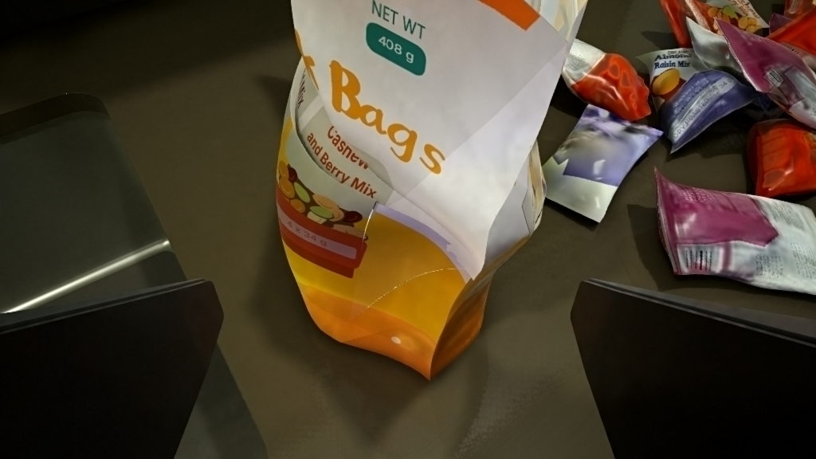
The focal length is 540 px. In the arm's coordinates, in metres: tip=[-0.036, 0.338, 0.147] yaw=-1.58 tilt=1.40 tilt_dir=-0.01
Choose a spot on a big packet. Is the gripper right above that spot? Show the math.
Big packet: pixel (424, 188)
Going straight down, the gripper lands: below the image
Offset right in the image: about 0.008 m
Offset up in the image: about 0.068 m
Image right, in the arm's axes = (cos(yaw), sin(yaw)) = (cos(-1.58), sin(-1.58)) = (-0.009, -1.000)
Image up, in the arm's axes = (-sin(yaw), cos(yaw)) = (1.000, -0.009)
Move = offset right * image right + offset up * image up = 0.008 * (-0.009, -1.000) + 0.068 * (1.000, -0.009) = (0.068, -0.009) m
Goal = tip + move = (-0.036, 0.338) + (0.068, -0.009) = (0.032, 0.329) m
Distance to move = sqrt(0.068^2 + (-0.009)^2) = 0.069 m
Lined up (within 0.02 m)? 0.069 >= 0.02, so no
